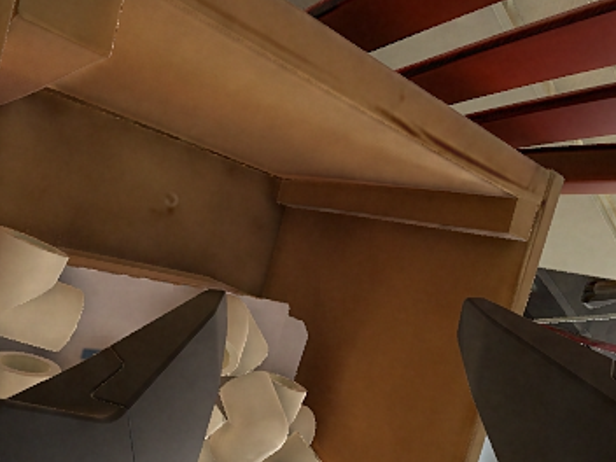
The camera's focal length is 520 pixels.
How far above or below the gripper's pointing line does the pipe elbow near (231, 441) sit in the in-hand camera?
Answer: 6.4 inches down
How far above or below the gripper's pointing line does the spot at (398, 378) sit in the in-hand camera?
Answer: 6.4 inches down
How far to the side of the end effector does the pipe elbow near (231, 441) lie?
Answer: 2.0 inches to the left
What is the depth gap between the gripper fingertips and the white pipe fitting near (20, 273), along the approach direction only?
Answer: around 4.4 inches
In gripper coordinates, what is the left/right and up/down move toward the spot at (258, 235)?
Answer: 2.0 inches to the left and 4.5 inches down
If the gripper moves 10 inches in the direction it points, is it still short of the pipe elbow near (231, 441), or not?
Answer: no
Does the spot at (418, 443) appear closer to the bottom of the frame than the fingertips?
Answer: yes
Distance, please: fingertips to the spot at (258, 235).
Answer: around 14.9 inches
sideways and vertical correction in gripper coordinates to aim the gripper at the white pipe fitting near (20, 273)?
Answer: 5.3 inches to the left and 1.6 inches down
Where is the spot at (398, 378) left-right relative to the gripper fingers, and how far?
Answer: 2.3 inches to the right
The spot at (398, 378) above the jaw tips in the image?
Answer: no
